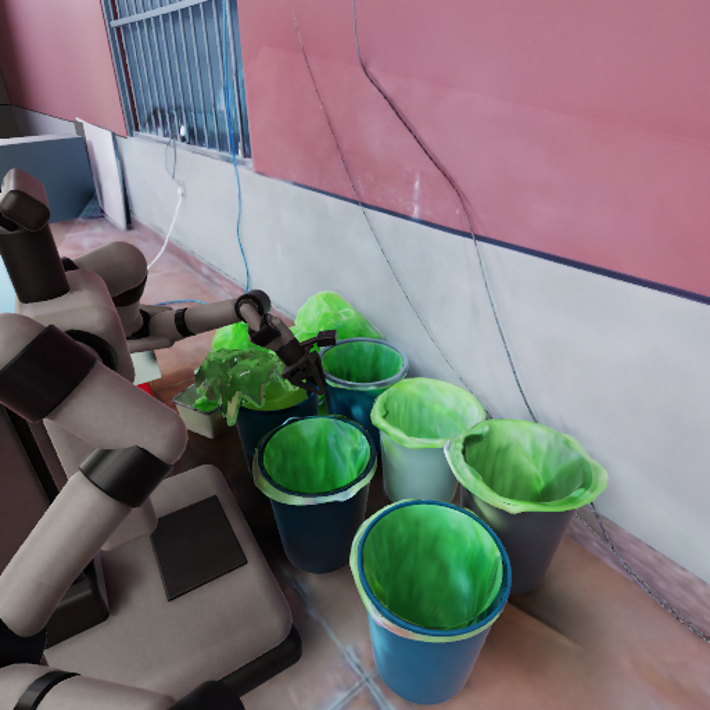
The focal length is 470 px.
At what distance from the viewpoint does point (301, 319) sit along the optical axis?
160.7 centimetres

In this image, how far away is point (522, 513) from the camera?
89.1 cm

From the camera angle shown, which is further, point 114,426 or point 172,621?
point 172,621

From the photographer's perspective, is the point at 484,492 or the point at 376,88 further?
the point at 376,88

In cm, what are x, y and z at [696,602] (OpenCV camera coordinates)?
(69.5, 50.3, 96.3)

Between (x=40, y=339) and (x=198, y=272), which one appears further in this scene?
(x=198, y=272)

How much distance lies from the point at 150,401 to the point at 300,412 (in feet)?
2.11

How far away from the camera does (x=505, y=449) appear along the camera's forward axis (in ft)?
3.63

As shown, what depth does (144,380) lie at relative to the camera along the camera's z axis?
139.9 centimetres

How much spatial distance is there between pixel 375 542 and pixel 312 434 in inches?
13.44

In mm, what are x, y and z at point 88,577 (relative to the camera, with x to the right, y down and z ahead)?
(-446, 372, 792)

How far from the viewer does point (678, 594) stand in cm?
98.9

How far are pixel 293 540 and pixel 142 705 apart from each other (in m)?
0.67

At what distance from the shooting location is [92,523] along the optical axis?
52.7 centimetres

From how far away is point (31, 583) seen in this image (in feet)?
1.63

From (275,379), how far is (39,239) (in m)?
0.67

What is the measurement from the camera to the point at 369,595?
2.444 feet
